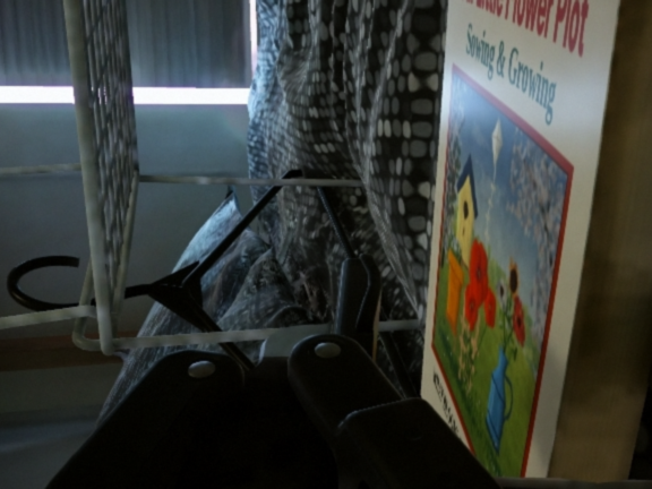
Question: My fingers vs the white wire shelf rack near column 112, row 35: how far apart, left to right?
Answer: Left 188 millimetres

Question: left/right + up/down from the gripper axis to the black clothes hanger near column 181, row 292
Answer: Left 148 millimetres, down 132 millimetres

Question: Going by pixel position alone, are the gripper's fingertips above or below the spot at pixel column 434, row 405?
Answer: Above

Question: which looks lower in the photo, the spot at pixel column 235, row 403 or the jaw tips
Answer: The spot at pixel column 235, row 403

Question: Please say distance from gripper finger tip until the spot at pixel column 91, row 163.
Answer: Roughly 232 millimetres

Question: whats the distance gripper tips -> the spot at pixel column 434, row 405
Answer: Roughly 129 millimetres

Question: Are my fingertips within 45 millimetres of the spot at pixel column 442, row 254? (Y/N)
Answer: N

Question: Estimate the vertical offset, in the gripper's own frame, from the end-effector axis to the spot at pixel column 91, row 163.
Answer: Down 21 millimetres

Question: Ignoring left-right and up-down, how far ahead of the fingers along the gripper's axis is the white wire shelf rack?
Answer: Roughly 334 millimetres

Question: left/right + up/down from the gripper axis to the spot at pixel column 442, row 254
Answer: Left 5 millimetres, down 32 millimetres

